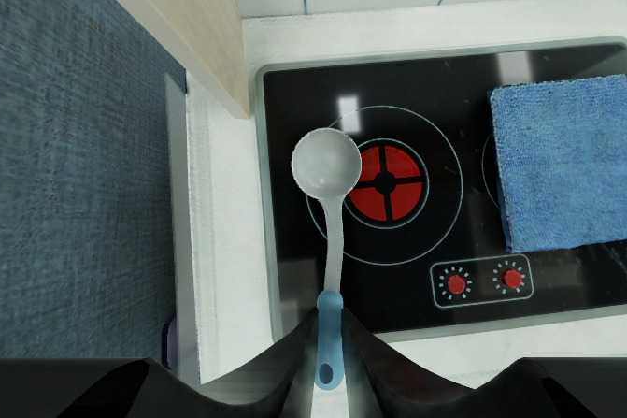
### Where does the blue cloth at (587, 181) lie vertically with respect to the gripper's line of approach, according to the wrist camera?
Up by 0.052 m.

### What direction, left or right, puts the gripper in line with the blue cloth?
Right.

### Estimate depth: the blue cloth.
0.142 m.

